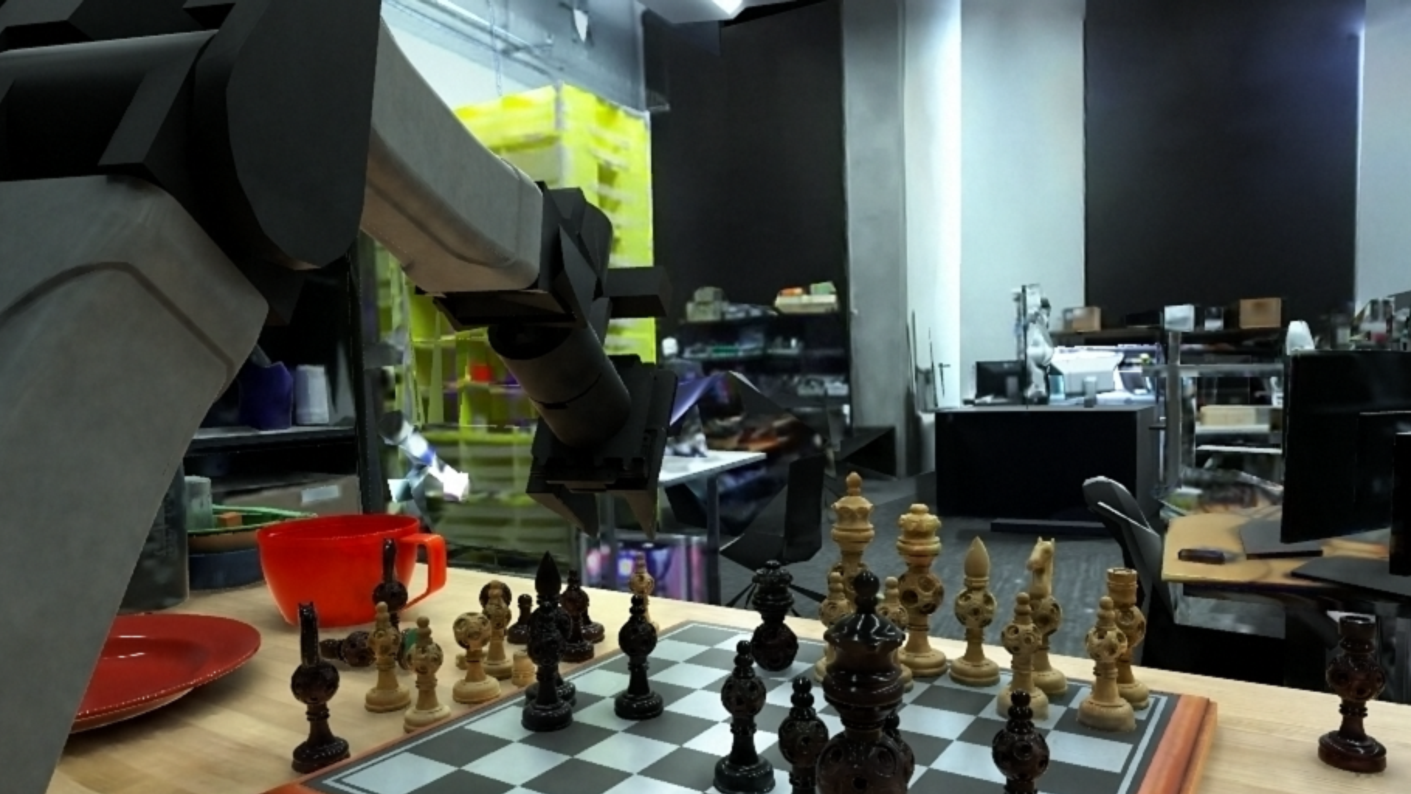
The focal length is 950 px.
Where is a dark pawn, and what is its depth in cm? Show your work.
Position in the image: (551, 645)
Edges: (547, 601), (547, 731)
Size in pixels = 731 − 601 = 130 px
Real size ≈ 7.0 cm
Depth = focal length × real size / size in pixels = 950 × 7.0 / 130 = 51.2 cm
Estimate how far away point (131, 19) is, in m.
0.275
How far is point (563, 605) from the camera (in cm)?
70.1
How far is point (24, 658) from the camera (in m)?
0.195
